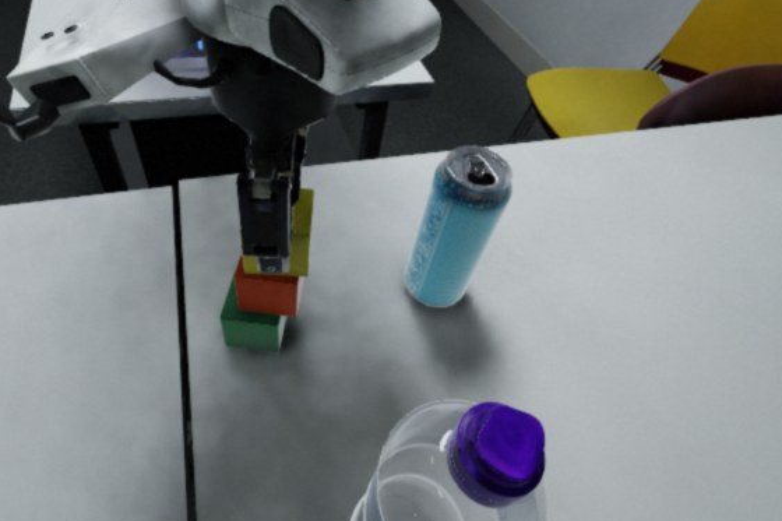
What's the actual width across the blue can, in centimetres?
6.3 centimetres
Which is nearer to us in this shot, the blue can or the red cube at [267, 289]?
the red cube
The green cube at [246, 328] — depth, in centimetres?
40.1 centimetres
